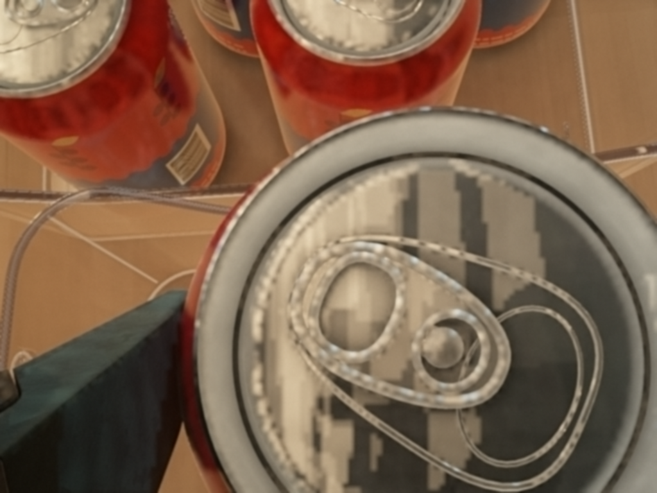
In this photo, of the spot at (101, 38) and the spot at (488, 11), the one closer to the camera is the spot at (101, 38).
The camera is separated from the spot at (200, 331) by 0.076 m.
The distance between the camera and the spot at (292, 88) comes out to 0.200 m.
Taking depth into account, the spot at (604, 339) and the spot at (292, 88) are 0.139 m apart.
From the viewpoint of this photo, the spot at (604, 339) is 0.079 m away.
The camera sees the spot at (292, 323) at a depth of 0.080 m.
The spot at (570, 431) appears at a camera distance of 0.077 m.
